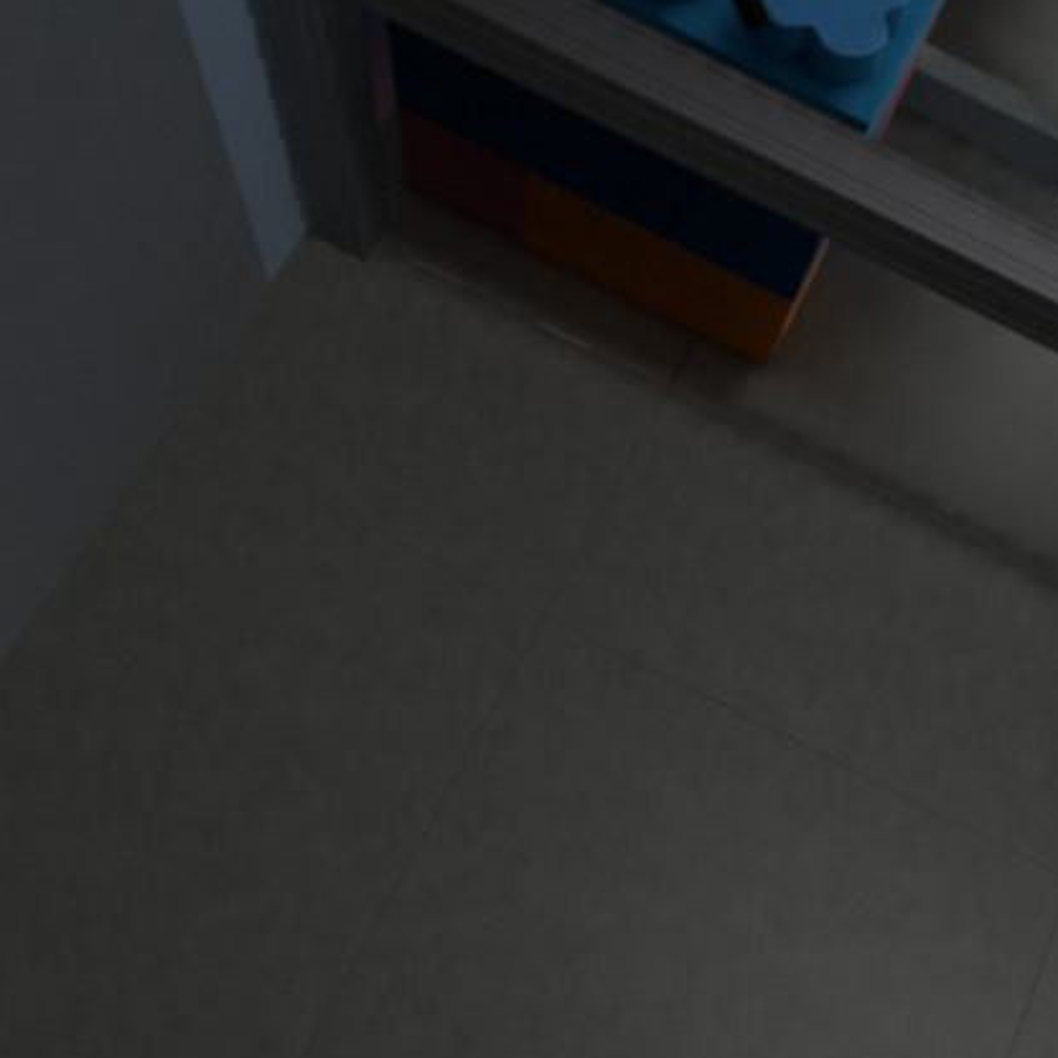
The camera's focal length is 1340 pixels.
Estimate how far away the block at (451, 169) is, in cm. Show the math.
Actual size ≈ 15.1 cm
Edges: (401, 147), (528, 205)
Size in pixels = √((528 - 401)² + (205 - 147)²) = 140 px
Depth = focal length · actual size / size in pixels = 1340 · 15.1 / 140 = 144.5 cm
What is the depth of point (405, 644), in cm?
133.3
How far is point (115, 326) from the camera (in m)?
1.173
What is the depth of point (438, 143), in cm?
139.0
